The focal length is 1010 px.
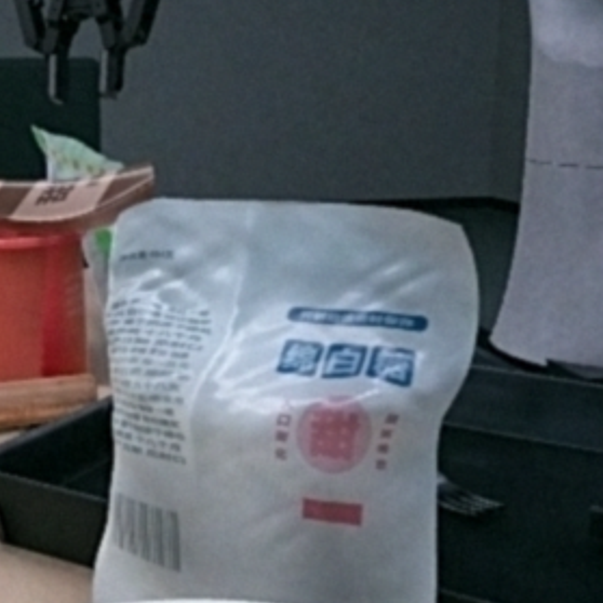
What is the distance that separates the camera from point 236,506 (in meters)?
0.33

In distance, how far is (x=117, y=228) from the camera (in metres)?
0.37

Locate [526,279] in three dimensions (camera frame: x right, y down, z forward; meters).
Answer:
(0.160, -0.017, 0.760)

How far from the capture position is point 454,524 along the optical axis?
0.49m

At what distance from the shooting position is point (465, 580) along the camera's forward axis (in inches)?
17.33

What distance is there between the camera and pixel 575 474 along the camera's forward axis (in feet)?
1.84

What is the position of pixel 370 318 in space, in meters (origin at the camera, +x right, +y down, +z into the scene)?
(0.022, 0.005, 0.336)

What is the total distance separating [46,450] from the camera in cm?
49.9

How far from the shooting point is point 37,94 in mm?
2032

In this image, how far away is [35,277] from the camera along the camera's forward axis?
641 millimetres

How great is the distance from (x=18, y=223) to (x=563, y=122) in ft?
1.25

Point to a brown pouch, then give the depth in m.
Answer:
(18, 208), 0.645 m
